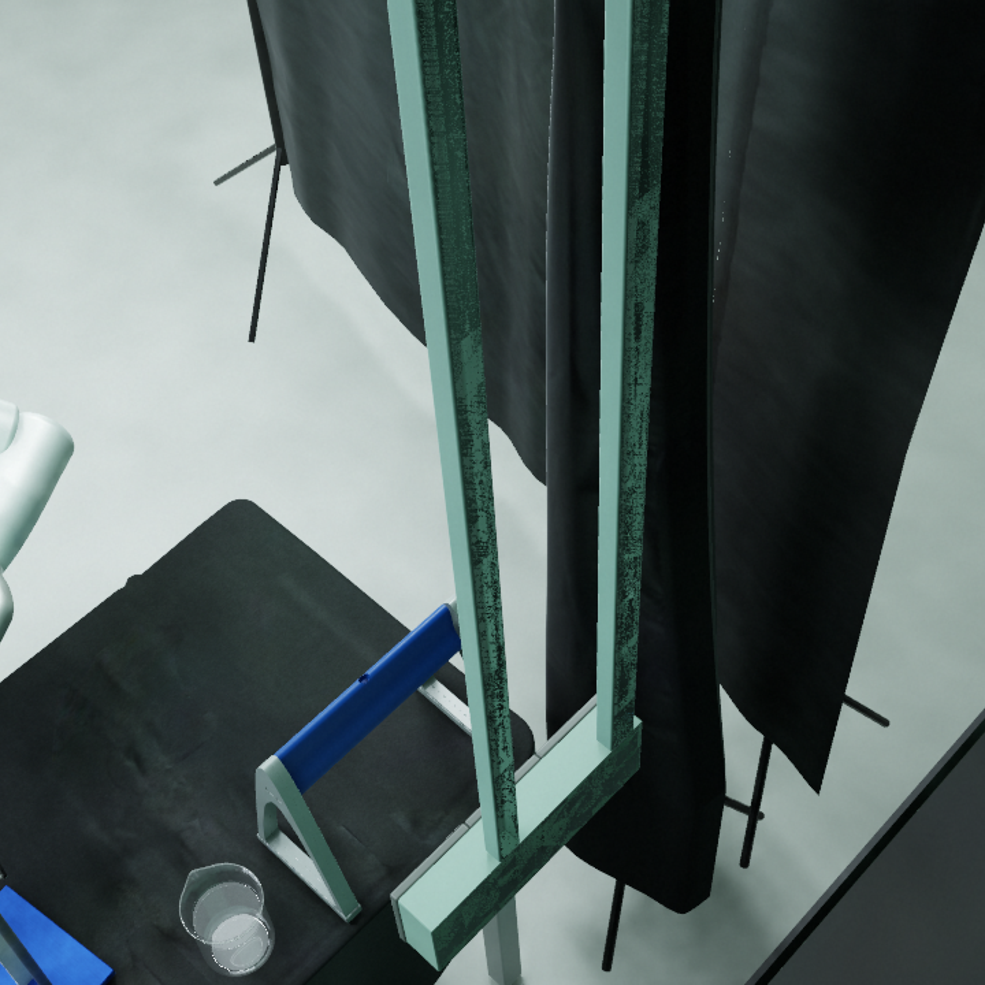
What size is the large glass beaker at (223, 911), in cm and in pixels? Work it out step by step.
Physical size ~ 13.3 cm
Edges: (210, 865), (242, 975)
Size in the image = sqrt((242 - 210)**2 + (975 - 865)**2) = 115 px
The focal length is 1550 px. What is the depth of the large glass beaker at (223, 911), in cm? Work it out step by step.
Depth = focal length * physical size / size in the image = 1550 * 13.3 / 115 = 179.3 cm
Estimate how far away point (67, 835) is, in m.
1.888
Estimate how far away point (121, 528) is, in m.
3.132
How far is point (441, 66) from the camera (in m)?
0.638
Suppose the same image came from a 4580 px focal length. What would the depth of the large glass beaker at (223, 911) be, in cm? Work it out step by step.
Depth = focal length * physical size / size in the image = 4580 * 13.3 / 115 = 529.7 cm
